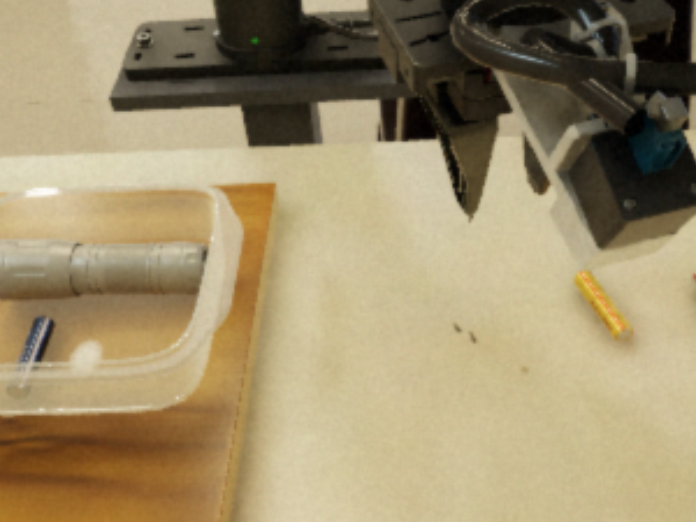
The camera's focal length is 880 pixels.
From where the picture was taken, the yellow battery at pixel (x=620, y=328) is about 43 centimeters away.
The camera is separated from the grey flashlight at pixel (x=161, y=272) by 44 centimeters.
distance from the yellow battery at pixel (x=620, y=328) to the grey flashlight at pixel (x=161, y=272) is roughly 23 centimeters
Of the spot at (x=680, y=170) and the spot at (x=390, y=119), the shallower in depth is the spot at (x=680, y=170).
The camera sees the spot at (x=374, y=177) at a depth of 55 centimeters.
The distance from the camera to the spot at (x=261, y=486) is 39 centimeters.
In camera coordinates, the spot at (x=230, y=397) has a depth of 41 centimeters.
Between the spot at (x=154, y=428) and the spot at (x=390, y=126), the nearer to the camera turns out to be the spot at (x=154, y=428).
